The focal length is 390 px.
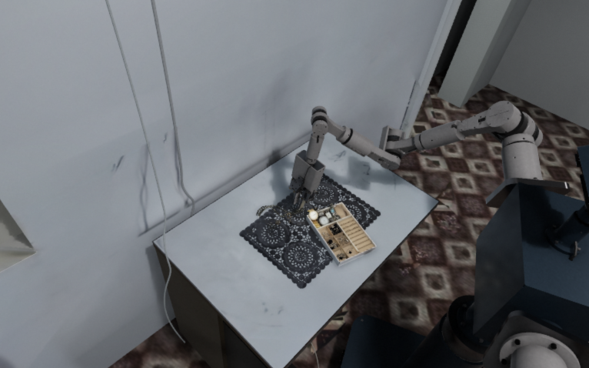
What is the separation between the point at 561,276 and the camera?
2.278 ft

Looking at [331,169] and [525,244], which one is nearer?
[525,244]

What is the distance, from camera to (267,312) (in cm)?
117.3

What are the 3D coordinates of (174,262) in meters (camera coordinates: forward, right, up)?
(1.261, -0.389, -0.252)

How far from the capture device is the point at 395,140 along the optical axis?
1.27 m

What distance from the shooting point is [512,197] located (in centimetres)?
86.0

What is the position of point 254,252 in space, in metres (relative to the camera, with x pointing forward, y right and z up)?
(1.314, -0.133, -0.229)

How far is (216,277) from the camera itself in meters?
1.24

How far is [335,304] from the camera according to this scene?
1.21 meters

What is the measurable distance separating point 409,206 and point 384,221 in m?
0.14

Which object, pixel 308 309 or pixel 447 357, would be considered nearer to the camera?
pixel 447 357

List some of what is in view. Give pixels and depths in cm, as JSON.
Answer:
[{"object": "jewelry organizer tray", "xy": [362, 242], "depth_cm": 135.7}, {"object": "dark grey lace mat", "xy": [258, 224], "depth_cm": 139.3}]

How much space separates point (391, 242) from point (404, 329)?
51.2 cm

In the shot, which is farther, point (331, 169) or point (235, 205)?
point (331, 169)

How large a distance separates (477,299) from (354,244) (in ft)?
1.72

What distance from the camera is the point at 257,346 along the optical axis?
110.0cm

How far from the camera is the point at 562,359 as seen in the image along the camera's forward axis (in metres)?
0.64

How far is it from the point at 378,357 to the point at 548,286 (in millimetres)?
1045
